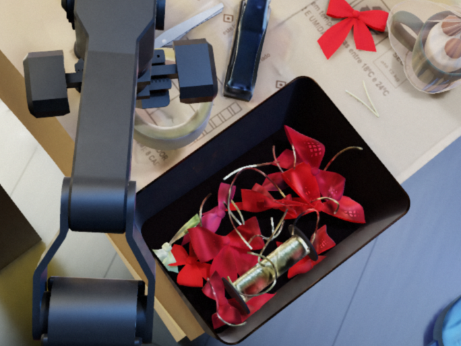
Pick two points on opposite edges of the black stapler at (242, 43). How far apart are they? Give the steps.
True size ≈ 3.9 cm
Edge pixels: (232, 41), (262, 48)
Size in pixels = √((262 - 232)² + (48 - 41)²) = 31 px
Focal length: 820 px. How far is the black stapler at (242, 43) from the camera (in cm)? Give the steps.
Depth = focal length · true size / size in pixels = 820 · 3.9 / 31 = 103.2 cm
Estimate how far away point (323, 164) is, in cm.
102.3
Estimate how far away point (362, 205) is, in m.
1.005
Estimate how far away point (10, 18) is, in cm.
101.1
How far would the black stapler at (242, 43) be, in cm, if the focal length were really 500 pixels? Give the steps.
Depth = focal length · true size / size in pixels = 500 · 3.9 / 31 = 62.9 cm
